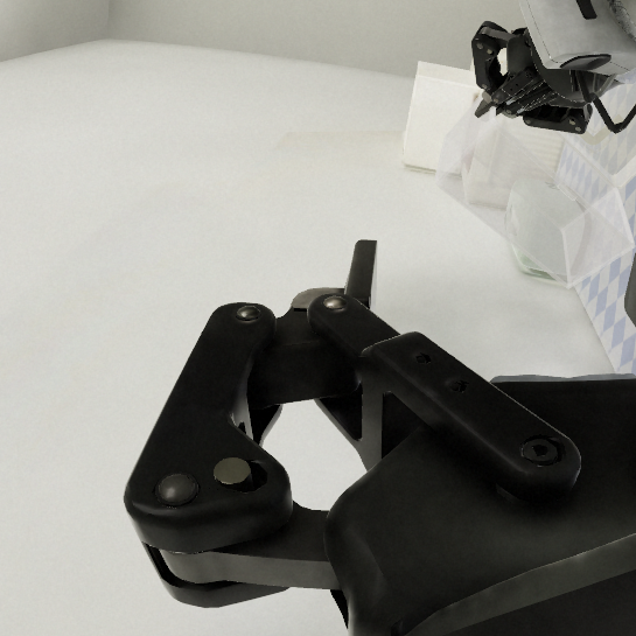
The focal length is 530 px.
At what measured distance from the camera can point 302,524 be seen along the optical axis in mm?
76

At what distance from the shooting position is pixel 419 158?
1123 mm

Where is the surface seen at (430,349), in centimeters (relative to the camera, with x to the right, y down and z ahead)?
(1.9, 0.6, 9.1)

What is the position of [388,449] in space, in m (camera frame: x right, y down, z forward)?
(0.013, 0.026, 0.101)

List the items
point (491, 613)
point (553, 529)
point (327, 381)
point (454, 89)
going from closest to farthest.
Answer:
point (491, 613) → point (553, 529) → point (327, 381) → point (454, 89)

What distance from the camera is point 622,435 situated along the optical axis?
0.076 meters

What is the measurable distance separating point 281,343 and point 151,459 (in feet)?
0.140

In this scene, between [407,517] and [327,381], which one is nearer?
[407,517]

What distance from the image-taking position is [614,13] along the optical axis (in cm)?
23.3

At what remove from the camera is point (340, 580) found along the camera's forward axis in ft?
0.214

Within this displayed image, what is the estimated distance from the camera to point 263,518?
71mm

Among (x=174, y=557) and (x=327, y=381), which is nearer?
(x=174, y=557)

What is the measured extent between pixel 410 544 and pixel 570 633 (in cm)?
3.3

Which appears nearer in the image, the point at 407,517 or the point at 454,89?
the point at 407,517

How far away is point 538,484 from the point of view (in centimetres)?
6.4

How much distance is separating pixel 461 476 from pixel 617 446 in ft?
0.087

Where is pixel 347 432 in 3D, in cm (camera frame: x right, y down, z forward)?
(0.6, 2.5, 11.2)

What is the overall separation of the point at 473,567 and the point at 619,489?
26 mm

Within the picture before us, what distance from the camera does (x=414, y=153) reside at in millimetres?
1118

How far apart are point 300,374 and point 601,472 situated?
6.5cm

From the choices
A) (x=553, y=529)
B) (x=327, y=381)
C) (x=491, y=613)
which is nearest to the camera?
(x=491, y=613)

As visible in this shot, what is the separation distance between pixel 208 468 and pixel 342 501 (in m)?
0.020

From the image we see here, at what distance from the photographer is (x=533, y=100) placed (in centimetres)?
37.7
